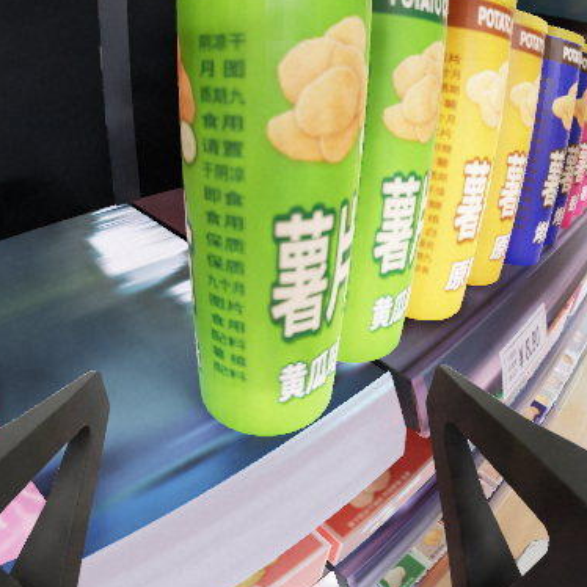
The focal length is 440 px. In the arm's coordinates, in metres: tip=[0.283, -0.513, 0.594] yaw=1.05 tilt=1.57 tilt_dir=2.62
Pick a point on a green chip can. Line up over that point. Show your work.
Green chip can: at (258, 30)
Spot straight below the gripper: below the image
Error right in the image ≈ -0.004 m
Error up in the image ≈ 0.051 m
Image right, in the arm's axes = (cos(yaw), sin(yaw)) = (cos(1.05), sin(1.05)) = (0.498, 0.867)
Image up, in the arm's axes = (-sin(yaw), cos(yaw)) = (-0.867, 0.498)
Move = error right × image right + error up × image up = -0.004 × (0.498, 0.867) + 0.051 × (-0.867, 0.498) = (-0.046, 0.022) m
Target = tip + move = (0.283, -0.513) + (-0.046, 0.022) = (0.237, -0.491) m
Length of the move = √((-0.046)² + 0.022²) = 0.051 m
Lined up already (within 0.02 m)? 0.051 ≥ 0.02, so no
